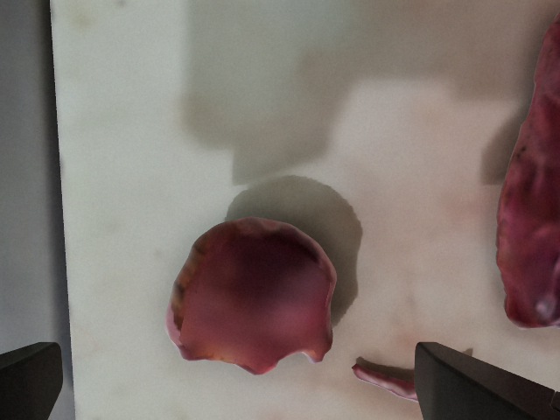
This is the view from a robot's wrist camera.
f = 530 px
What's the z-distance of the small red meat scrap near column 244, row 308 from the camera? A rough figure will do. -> 15 cm
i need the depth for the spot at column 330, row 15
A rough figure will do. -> 17 cm
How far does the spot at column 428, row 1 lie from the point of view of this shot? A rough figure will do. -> 17 cm
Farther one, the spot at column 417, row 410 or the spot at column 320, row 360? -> The spot at column 417, row 410
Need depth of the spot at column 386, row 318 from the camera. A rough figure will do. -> 18 cm
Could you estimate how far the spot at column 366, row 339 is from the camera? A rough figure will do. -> 18 cm
